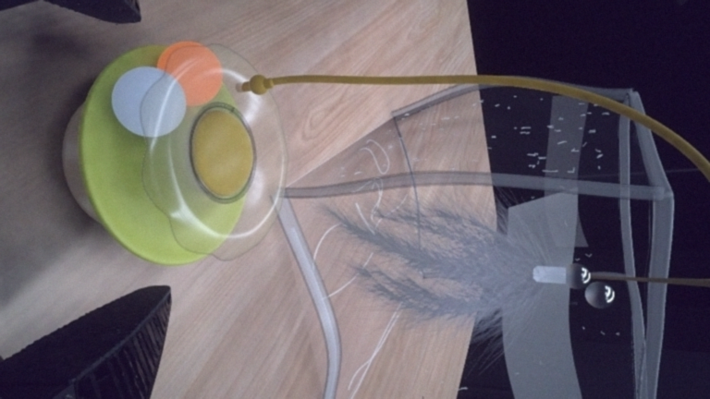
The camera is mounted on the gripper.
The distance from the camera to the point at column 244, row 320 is 28.6 centimeters.
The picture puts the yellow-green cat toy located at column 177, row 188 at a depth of 16.5 centimeters.
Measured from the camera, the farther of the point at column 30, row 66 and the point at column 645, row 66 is the point at column 645, row 66.
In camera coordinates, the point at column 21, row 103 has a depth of 17.7 centimeters.
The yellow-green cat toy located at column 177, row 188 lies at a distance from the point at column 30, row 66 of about 7.5 centimeters.
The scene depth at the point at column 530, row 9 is 178.8 centimeters.
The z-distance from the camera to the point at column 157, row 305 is 16.1 centimeters.
